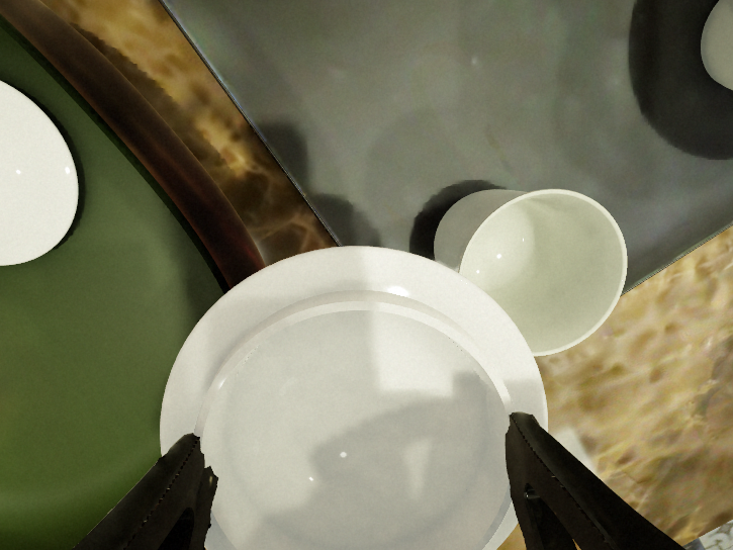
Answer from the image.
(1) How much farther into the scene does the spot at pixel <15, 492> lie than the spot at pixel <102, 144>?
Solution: By about 2.3 inches.
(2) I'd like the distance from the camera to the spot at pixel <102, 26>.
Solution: About 10.0 inches from the camera.
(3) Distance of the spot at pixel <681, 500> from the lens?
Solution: About 15.1 inches.
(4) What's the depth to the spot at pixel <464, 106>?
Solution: It's 10.7 inches away.
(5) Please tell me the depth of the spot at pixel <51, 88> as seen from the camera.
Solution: That's 8.2 inches.
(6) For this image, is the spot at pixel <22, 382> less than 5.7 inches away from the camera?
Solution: No
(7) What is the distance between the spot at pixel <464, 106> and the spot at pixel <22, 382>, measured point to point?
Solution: Around 13.1 inches.
